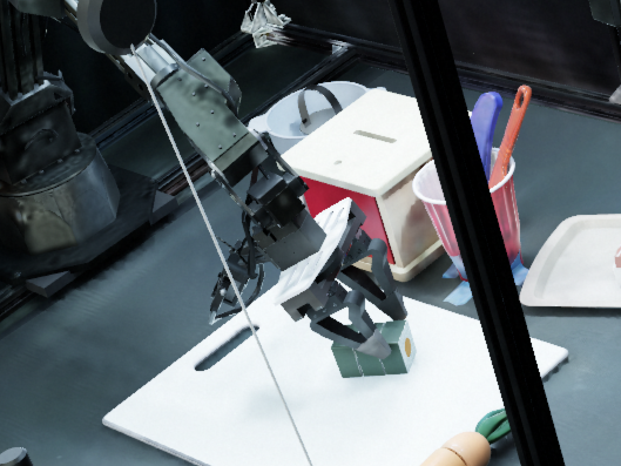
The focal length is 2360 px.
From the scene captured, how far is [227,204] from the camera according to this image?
8.346ft

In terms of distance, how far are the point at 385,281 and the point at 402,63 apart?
568 mm

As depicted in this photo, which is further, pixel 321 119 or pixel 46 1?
pixel 321 119

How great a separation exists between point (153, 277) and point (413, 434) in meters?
0.47

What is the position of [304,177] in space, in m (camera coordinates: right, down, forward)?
(-0.006, -0.055, 2.355)

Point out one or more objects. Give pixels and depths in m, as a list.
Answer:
- toy carrot (481,439): 2.014 m
- orange-red utensil (513,130): 2.216 m

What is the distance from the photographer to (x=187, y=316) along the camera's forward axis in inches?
93.51

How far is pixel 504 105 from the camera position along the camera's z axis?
256.2 cm

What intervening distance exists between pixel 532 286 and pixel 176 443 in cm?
36.4

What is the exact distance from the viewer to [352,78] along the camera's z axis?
8.913 ft

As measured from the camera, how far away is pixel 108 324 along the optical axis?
7.886 ft

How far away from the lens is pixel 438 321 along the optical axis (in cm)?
223.0

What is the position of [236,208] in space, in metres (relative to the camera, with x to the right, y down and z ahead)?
(-0.079, -0.026, 2.532)

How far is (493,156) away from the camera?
226.6 cm

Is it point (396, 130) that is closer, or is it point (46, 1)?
point (46, 1)

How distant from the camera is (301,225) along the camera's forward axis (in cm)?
211.8

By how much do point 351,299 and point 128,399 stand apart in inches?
11.15
